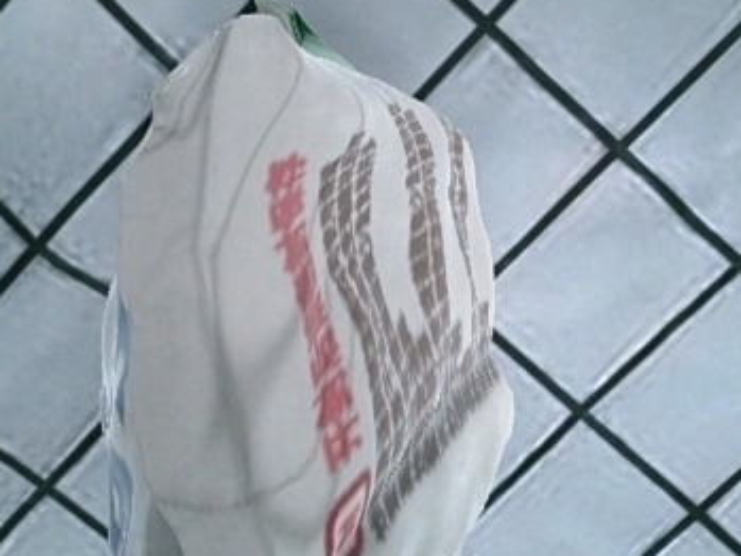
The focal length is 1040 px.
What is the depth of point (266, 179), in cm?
7.9
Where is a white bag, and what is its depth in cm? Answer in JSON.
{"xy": [330, 351], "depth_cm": 8.4}
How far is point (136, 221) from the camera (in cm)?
6.6
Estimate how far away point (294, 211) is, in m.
0.082
